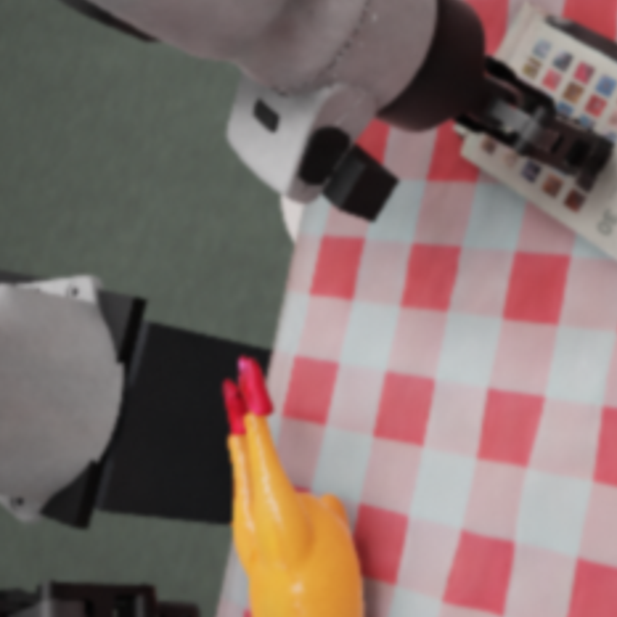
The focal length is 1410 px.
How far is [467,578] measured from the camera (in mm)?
800

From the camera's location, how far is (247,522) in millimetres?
866

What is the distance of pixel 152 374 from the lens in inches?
42.14

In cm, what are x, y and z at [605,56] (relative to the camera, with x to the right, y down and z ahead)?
(17.0, -14.4, 79.2)

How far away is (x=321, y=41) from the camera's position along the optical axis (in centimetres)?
62.3

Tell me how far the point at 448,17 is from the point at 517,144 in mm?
72

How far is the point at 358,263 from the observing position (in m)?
0.909

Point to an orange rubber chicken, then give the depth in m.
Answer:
[295, 554], 0.817 m

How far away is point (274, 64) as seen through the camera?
633mm

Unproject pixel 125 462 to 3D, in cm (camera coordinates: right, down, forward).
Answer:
(-13.2, 11.1, 106.5)

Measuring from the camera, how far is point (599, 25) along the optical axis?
814 millimetres

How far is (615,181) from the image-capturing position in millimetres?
772

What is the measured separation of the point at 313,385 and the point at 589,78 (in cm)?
26.7
